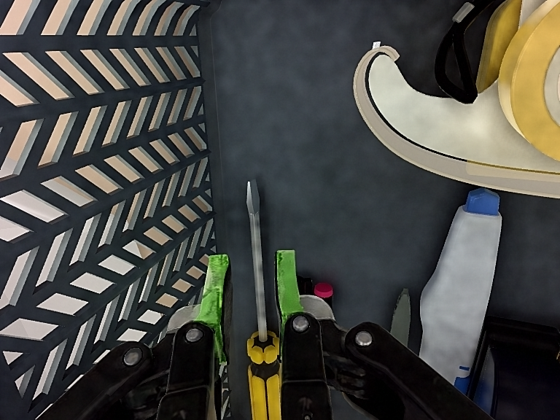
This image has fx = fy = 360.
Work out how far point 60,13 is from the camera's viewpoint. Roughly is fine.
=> About 0.18m.
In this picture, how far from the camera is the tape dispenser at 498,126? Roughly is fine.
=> About 0.11m.
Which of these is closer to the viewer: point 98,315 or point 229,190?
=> Point 98,315.
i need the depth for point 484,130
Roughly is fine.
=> About 0.12m.
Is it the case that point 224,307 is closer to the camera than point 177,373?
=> No.
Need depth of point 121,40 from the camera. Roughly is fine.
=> About 0.12m.
